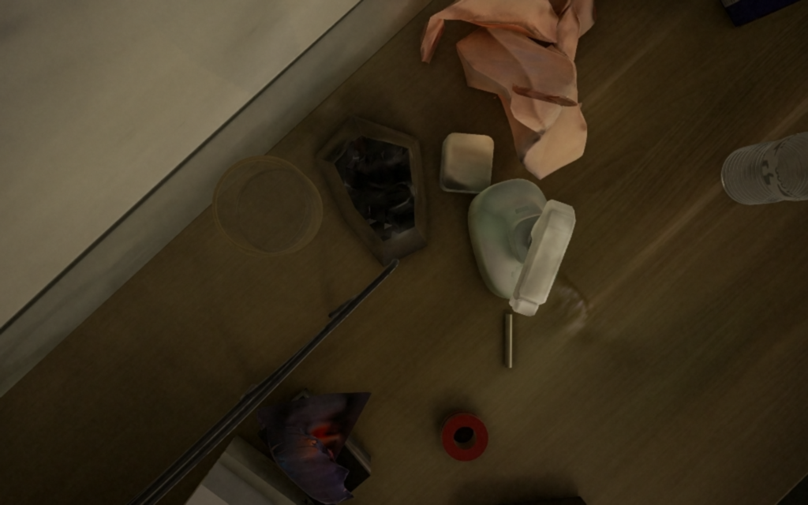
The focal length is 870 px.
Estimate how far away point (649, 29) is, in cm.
92.3
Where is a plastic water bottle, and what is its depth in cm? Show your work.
Pixel: (757, 181)
Endpoints: (763, 142), (768, 202)
Size in the image = √((768 - 763)² + (202 - 142)²) = 60 px
Actual size ≈ 6.0 cm
Distance from the camera = focal length × actual size / size in the image = 870 × 6.0 / 60 = 87.0 cm
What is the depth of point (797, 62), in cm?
92.9
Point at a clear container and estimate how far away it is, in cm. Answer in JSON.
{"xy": [248, 202], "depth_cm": 91.1}
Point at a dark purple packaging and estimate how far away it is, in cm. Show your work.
Pixel: (309, 441)
Endpoints: (314, 396), (314, 498)
Size in the image = 498 - 396 = 102 px
Actual size ≈ 10.0 cm
Distance from the camera = focal length × actual size / size in the image = 870 × 10.0 / 102 = 85.3 cm
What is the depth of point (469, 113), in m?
0.918
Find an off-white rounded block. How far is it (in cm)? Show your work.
Pixel: (465, 156)
Endpoints: (463, 192), (468, 134)
Size in the image = √((468 - 463)² + (192 - 134)²) = 58 px
Actual size ≈ 5.8 cm
Distance from the camera = focal length × actual size / size in the image = 870 × 5.8 / 58 = 87.0 cm
